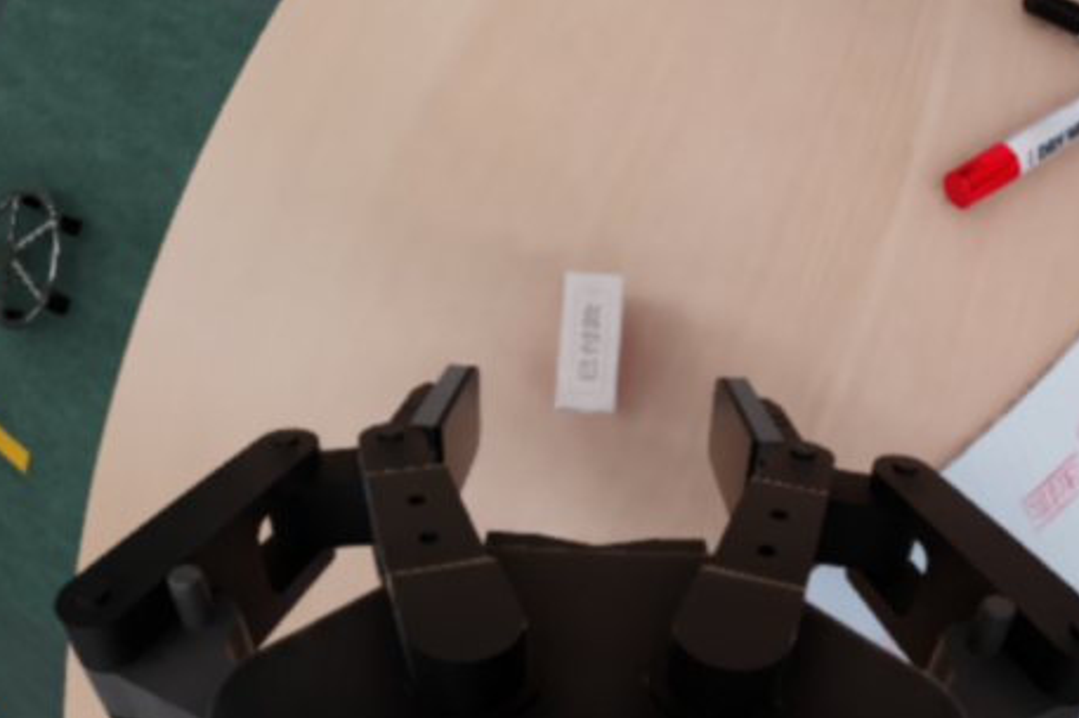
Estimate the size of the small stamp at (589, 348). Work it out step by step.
Real span ≈ 3.4 cm
Edge pixels: (584, 412), (595, 272)
Apparent span = sqrt((595 - 584)^2 + (412 - 272)^2) = 140 px
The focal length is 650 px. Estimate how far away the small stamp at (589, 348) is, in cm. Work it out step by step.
Depth = focal length * real span / apparent span = 650 * 3.4 / 140 = 15.8 cm
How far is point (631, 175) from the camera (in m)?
0.23
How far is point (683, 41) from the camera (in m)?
0.23
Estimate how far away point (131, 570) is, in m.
0.06
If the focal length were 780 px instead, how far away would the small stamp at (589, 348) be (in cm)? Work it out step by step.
Depth = focal length * real span / apparent span = 780 * 3.4 / 140 = 18.9 cm
